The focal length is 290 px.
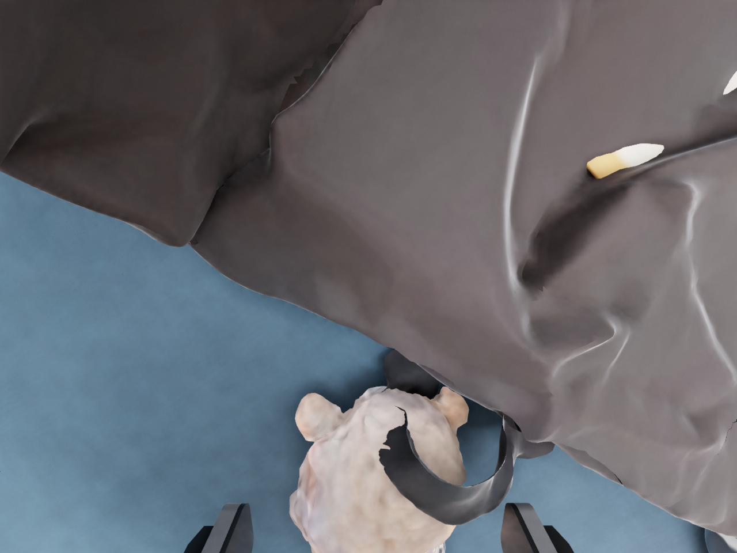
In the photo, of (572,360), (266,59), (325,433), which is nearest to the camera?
(266,59)

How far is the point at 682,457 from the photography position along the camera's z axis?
0.106m

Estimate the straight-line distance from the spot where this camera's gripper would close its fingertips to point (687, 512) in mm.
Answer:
117

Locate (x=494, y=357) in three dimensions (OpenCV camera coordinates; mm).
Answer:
(38, 24, 89)

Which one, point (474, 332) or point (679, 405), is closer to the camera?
point (474, 332)

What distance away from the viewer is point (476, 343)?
8.9 centimetres

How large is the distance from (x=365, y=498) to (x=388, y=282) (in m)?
0.071

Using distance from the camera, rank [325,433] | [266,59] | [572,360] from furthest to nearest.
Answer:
[325,433], [572,360], [266,59]

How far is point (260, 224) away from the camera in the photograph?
7.6 cm

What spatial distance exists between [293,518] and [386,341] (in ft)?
0.258

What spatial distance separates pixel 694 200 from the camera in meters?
0.083

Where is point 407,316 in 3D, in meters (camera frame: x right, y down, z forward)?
(0.012, 0.012, 0.089)

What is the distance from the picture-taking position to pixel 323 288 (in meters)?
0.086

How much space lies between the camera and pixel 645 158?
4.14 inches

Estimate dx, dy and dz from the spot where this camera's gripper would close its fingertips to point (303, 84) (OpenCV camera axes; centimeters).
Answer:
(-2.7, -15.0, 0.1)

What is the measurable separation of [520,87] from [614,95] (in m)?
0.050

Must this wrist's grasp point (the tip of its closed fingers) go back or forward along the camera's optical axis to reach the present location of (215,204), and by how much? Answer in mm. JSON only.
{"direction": "back", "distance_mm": 30}

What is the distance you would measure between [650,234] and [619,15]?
65 mm

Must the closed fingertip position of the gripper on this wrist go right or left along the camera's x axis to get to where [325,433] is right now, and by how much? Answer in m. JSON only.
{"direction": "left", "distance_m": 0.020}

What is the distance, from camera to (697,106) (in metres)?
0.102

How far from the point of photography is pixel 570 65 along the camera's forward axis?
0.089m

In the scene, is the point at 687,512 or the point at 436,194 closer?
the point at 436,194

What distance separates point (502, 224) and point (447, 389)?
0.077 metres

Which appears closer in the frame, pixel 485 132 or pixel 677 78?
pixel 485 132

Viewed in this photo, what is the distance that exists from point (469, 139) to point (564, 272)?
5.2 cm

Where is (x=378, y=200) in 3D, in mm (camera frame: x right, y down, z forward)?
(2, -18, 70)

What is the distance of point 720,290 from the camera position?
10.3cm
